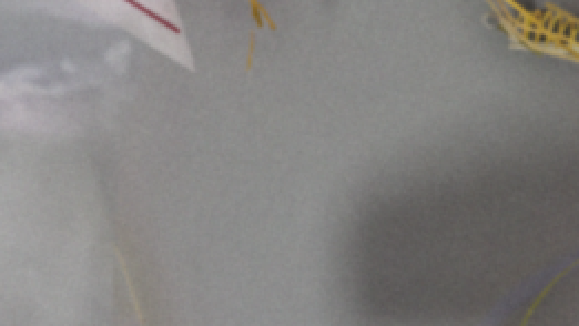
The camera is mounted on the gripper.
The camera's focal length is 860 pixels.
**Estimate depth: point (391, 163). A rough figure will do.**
The camera's distance to point (391, 163) comes out to 21cm.

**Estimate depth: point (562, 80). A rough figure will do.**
The camera's distance to point (562, 80) comes out to 20cm.

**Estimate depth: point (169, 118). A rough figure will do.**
The camera's distance to point (169, 118) comes out to 21cm.

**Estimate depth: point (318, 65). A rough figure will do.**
The camera's distance to point (318, 65) comes out to 20cm.

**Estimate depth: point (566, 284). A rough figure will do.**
The camera's distance to point (566, 284) comes out to 20cm.

